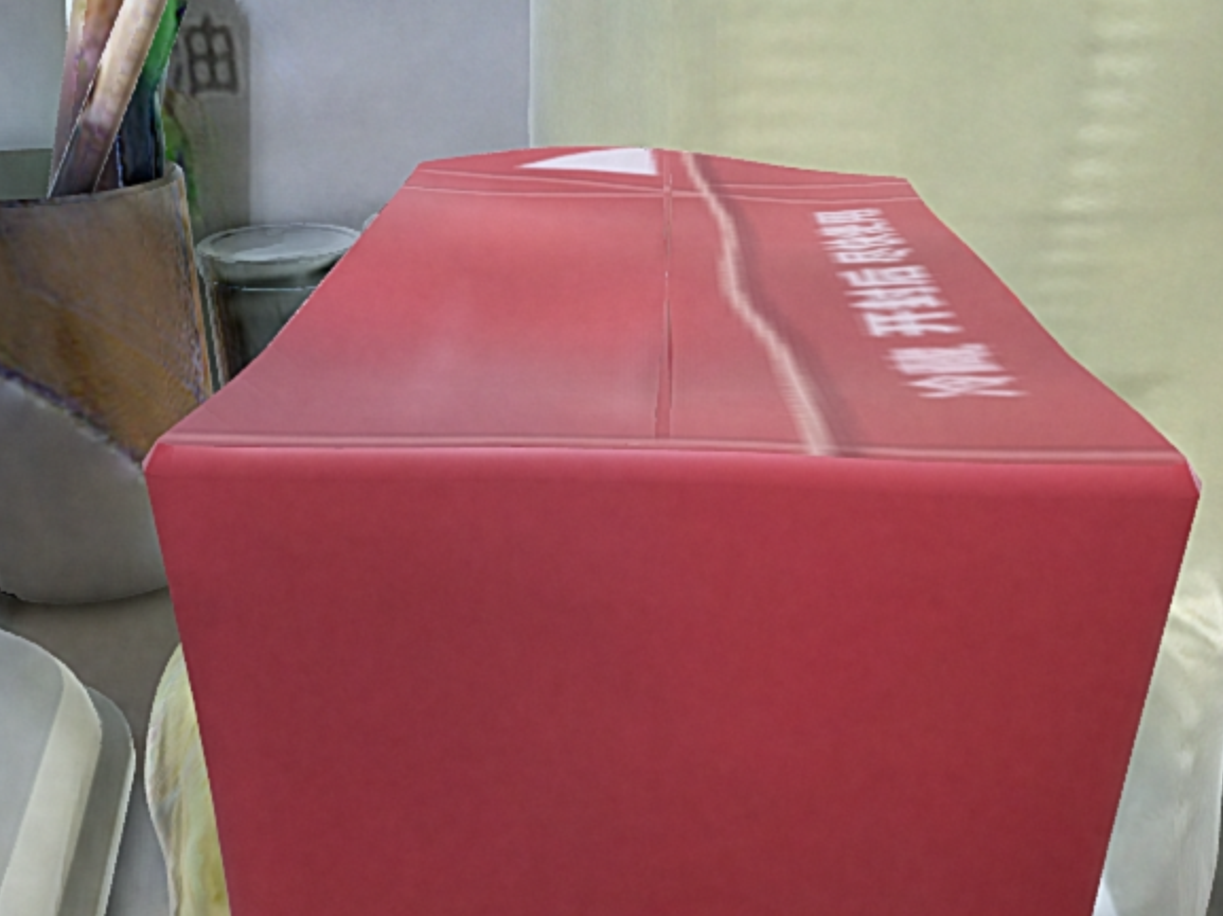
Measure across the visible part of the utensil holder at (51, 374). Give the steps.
True span ~ 16.8 cm
Edge pixels: (18, 150), (79, 602)
Span in pixels = sqrt((79 - 18)**2 + (602 - 150)**2) = 456 px
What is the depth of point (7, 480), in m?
0.432
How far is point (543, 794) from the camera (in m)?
0.078
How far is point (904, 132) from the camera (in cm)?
28.4
